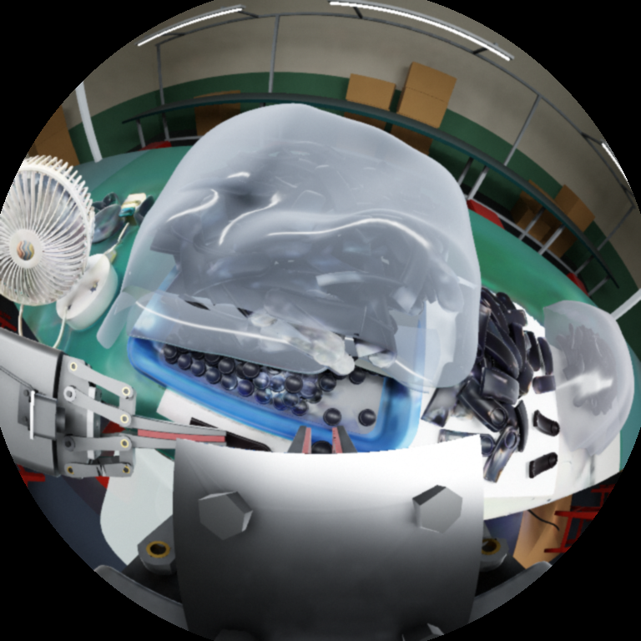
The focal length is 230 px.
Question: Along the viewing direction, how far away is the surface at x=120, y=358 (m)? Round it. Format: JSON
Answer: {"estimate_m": 0.20}

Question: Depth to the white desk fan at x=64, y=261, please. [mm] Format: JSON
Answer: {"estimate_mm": 130}

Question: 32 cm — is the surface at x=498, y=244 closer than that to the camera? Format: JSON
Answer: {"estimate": false}

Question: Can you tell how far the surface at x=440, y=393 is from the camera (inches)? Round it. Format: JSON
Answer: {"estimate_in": 8}

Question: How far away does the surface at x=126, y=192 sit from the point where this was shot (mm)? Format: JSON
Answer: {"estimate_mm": 362}

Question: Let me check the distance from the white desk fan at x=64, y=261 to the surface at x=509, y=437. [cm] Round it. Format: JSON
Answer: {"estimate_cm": 54}

